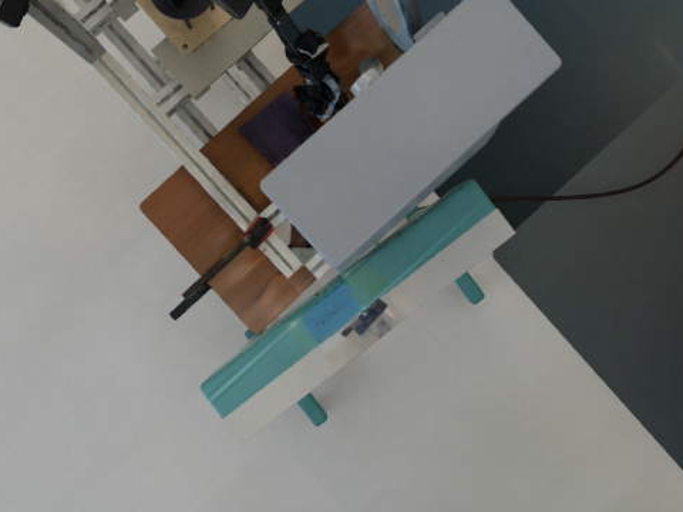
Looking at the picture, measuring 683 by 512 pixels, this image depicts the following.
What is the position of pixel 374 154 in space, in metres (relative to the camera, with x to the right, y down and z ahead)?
(0.039, -0.119, 0.756)

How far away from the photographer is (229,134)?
4.008ft

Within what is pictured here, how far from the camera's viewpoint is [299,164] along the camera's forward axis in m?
0.754

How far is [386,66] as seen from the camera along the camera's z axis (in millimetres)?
1228

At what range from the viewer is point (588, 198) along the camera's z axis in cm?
196.4

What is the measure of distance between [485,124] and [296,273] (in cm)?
56.3

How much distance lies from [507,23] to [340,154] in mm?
250

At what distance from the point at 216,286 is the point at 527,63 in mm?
705

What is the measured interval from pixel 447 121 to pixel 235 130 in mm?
570

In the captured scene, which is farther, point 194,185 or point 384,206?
point 194,185

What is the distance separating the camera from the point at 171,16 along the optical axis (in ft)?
3.406

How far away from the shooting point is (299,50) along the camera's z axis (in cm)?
94.0

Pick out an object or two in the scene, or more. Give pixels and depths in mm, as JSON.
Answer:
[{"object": "washing machine", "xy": [374, 147], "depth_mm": 756}]

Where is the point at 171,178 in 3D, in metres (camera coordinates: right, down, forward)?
(-0.316, -0.145, 1.219)

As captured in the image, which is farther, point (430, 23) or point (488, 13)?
point (430, 23)

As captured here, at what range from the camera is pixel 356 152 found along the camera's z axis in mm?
755

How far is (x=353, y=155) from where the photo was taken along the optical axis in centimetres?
75.5
